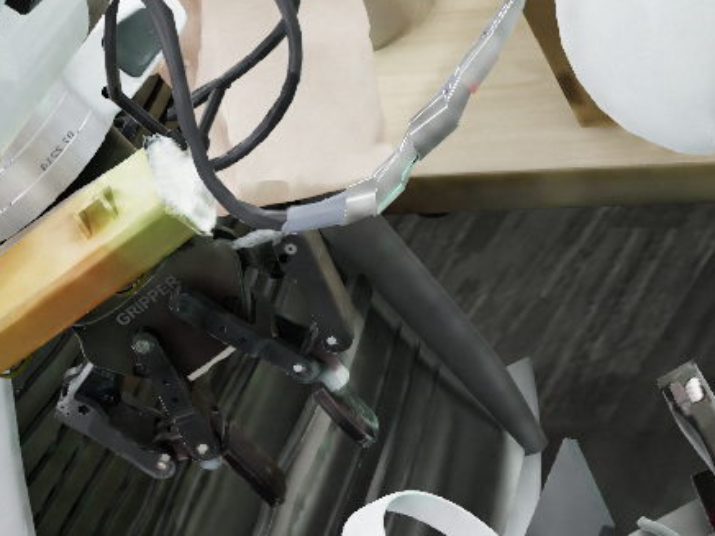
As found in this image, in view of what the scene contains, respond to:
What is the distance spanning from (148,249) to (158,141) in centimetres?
4.2

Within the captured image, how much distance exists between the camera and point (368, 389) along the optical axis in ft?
6.887

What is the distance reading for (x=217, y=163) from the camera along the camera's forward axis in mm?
1343

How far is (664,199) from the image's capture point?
199.5 centimetres

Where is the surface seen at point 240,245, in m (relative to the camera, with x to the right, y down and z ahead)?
(-0.048, -0.010, 1.456)

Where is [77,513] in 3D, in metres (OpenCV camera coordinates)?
(-0.145, 0.127, 1.818)

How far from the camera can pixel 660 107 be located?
1.253 meters

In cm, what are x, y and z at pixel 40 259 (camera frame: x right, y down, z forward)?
(-12.3, -0.3, 136.7)

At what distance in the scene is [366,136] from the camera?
170.6cm

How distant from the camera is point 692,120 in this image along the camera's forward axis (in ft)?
4.111

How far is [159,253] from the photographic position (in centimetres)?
135.2

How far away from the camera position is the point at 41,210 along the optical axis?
1407 mm

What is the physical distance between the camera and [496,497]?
2136 millimetres

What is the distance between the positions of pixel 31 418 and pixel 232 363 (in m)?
0.251
